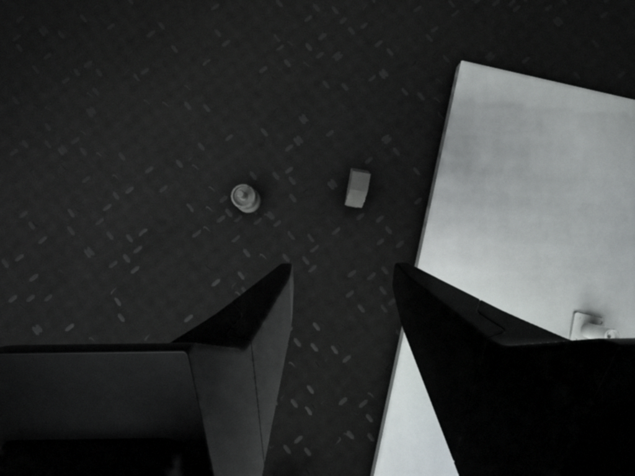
Which one's further back, the spot at (259, 395) or the small stepped cylinder at (247, 199)?
The small stepped cylinder at (247, 199)

Distance of the spot at (457, 156) from the lens?
Approximately 18.4 cm

i need the depth for the spot at (451, 302)
Approximately 7.6 cm

Distance, the spot at (259, 395) to the small stepped cylinder at (247, 199)?
Approximately 12.3 cm

What depth would a depth sensor at the camera report for the spot at (278, 13)?
Approximately 19.4 cm

In terms of distance to the camera, which is greater: the spot at (255, 450) or the spot at (211, 85)?
The spot at (211, 85)

